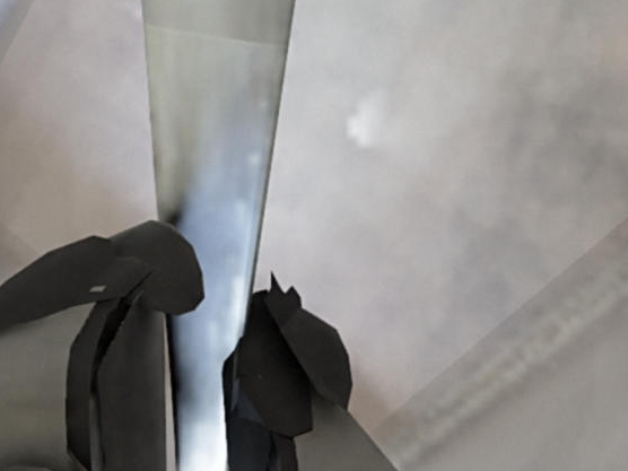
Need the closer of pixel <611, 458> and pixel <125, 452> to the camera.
pixel <125, 452>
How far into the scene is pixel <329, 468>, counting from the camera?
9.7 cm
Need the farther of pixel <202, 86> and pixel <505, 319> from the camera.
pixel <505, 319>
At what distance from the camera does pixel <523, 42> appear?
22.8 cm
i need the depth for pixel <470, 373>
26.9 cm
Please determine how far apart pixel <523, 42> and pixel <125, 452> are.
17.5 cm
